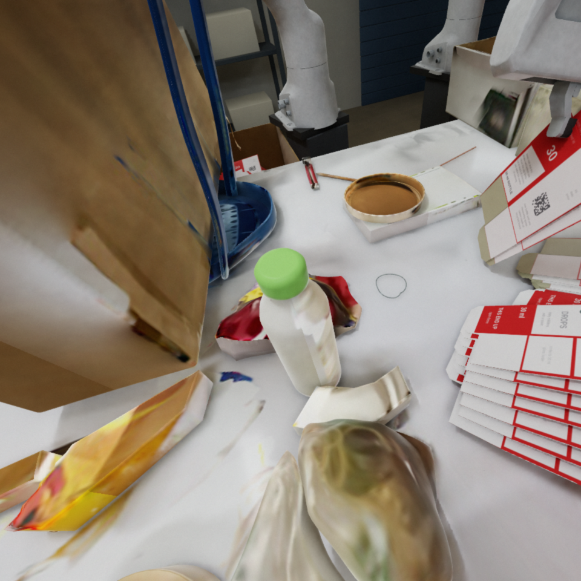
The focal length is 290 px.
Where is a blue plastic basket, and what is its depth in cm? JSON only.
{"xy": [244, 227], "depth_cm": 55.7}
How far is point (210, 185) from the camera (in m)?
0.37
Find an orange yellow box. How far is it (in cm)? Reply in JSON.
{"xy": [83, 477], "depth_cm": 27.5}
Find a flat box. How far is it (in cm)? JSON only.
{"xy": [571, 256], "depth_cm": 41.5}
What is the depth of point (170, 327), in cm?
30.5
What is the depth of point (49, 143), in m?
0.23
